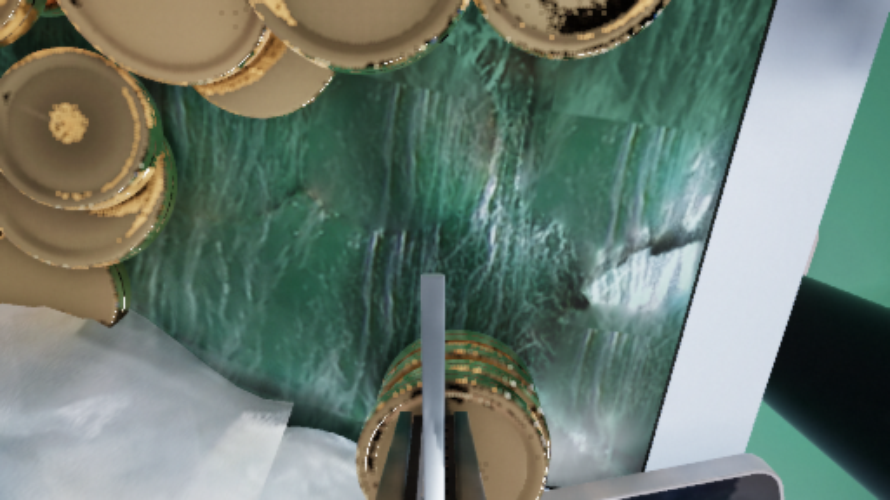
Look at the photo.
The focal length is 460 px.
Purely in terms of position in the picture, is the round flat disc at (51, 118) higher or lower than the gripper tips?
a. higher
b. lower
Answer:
a.
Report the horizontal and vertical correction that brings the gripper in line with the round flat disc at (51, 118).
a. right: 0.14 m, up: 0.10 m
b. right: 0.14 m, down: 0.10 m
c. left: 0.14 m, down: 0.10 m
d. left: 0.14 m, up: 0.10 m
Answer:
d.
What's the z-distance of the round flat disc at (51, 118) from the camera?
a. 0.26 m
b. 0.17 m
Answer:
b.
